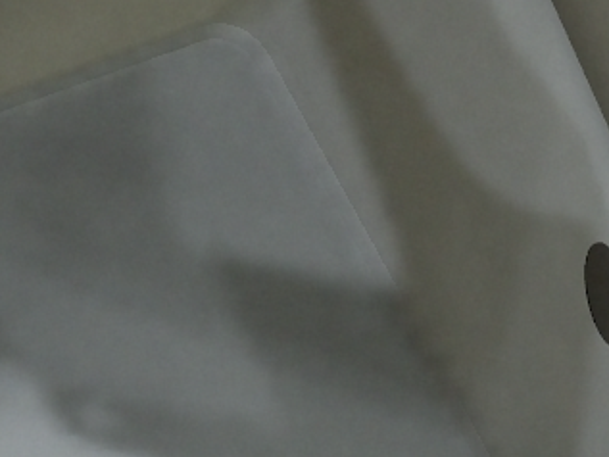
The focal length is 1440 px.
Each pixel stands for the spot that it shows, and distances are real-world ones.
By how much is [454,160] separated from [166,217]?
3.0 centimetres

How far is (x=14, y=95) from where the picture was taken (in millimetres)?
135

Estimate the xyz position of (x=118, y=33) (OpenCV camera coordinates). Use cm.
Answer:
(-1.7, -1.8, 13.4)

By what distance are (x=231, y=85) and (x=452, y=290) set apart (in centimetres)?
3.2

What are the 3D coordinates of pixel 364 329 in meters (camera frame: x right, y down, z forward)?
(0.006, 0.009, 0.133)

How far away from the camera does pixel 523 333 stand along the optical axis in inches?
5.88

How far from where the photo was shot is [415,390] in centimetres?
13.5

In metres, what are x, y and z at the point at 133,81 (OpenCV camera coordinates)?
(-0.015, -0.013, 0.127)

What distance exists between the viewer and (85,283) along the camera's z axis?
14.4 centimetres

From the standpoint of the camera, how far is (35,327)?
0.493ft

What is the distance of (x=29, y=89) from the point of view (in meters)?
0.134

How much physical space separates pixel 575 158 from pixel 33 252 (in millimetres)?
66

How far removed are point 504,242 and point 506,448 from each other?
22 millimetres

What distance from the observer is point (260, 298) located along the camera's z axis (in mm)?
136

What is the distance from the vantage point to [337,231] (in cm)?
12.8

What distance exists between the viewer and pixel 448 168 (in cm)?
14.3
